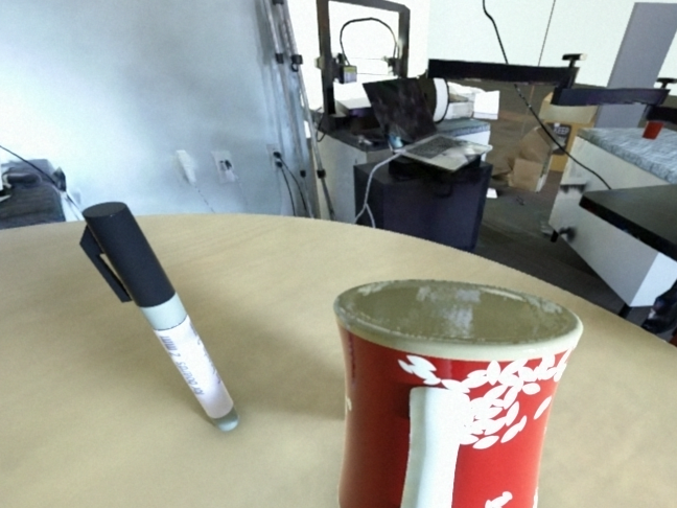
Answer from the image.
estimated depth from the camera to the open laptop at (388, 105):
130.4 cm.
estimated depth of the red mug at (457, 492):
8.9 cm.
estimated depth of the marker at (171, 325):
15.4 cm.
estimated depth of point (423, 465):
7.3 cm.
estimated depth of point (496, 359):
7.9 cm.
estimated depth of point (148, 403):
22.3 cm.
